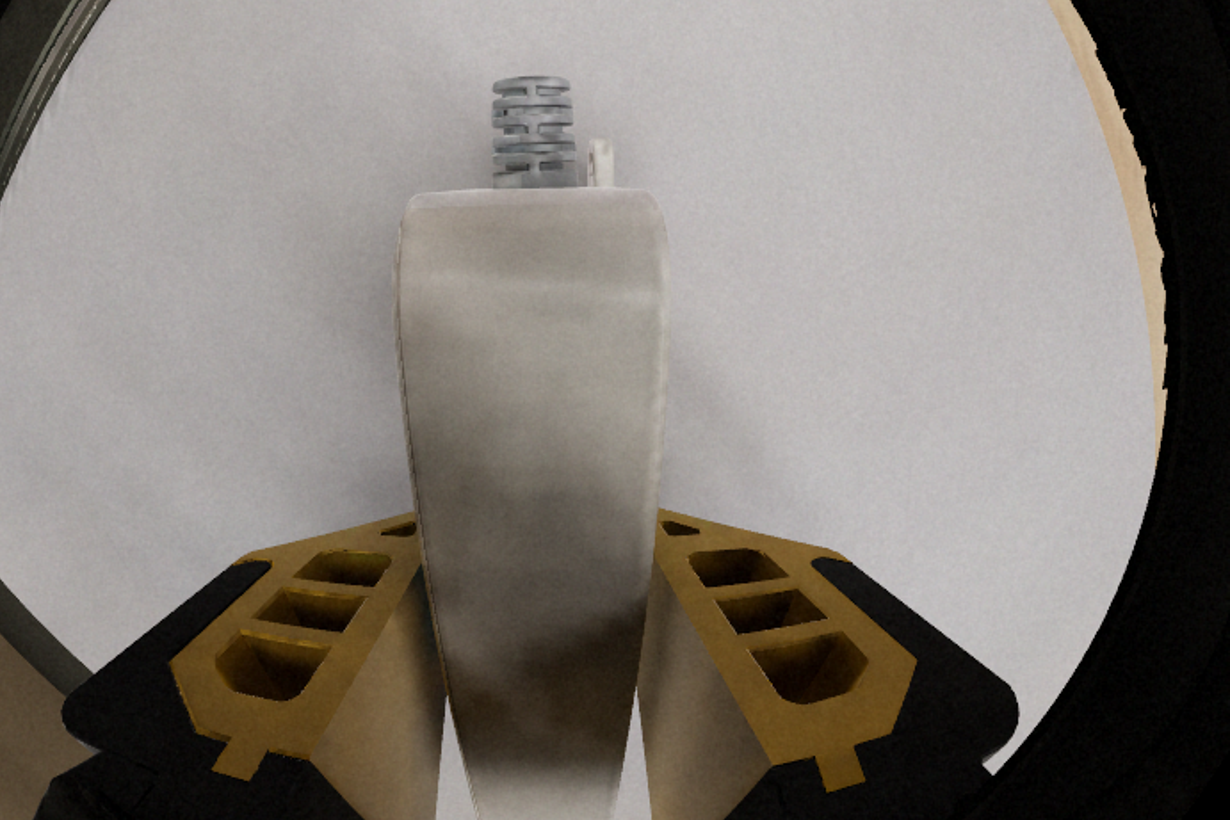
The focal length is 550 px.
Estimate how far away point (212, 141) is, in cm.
11.5
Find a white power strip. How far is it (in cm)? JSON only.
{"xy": [508, 495], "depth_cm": 5.6}
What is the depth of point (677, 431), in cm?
13.8
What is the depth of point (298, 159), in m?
0.117
